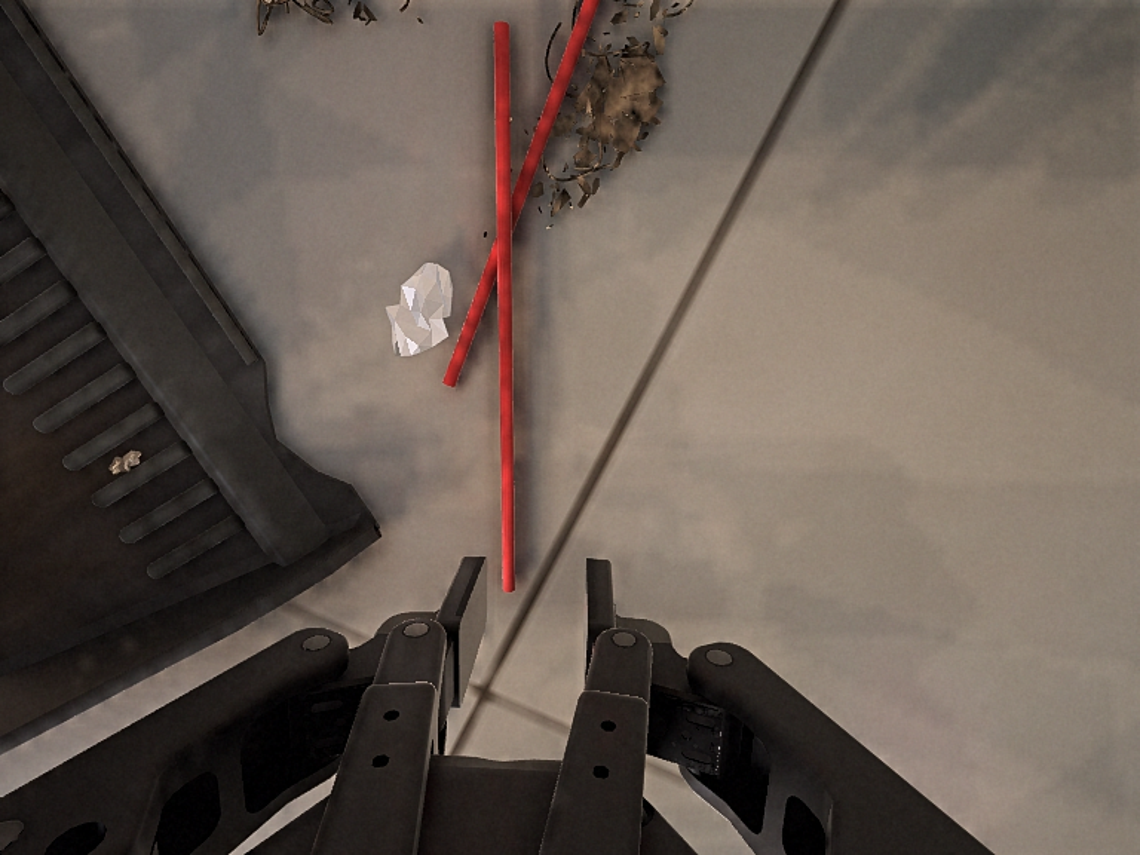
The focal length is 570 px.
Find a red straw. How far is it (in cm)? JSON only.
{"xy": [503, 348], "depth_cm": 21.7}
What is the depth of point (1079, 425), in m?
0.23
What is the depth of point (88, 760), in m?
0.08
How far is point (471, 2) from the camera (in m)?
0.20
